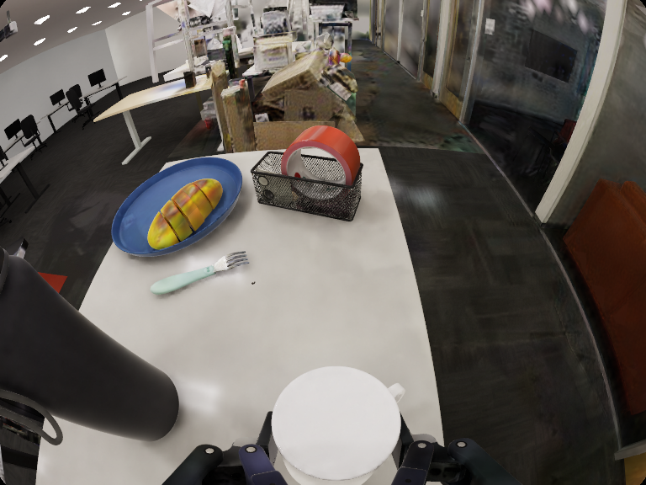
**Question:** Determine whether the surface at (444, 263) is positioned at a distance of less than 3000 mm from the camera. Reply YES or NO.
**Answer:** YES.

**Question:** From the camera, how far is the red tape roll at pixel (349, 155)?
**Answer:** 326 mm.

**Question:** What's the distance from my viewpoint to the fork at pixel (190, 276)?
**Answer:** 310 mm.

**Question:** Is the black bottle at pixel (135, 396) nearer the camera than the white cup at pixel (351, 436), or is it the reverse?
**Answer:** The white cup.

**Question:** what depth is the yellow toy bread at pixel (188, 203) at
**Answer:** 359 mm.

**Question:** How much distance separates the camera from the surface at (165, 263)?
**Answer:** 334 mm.

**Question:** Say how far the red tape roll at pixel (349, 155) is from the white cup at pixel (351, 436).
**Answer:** 296 mm.

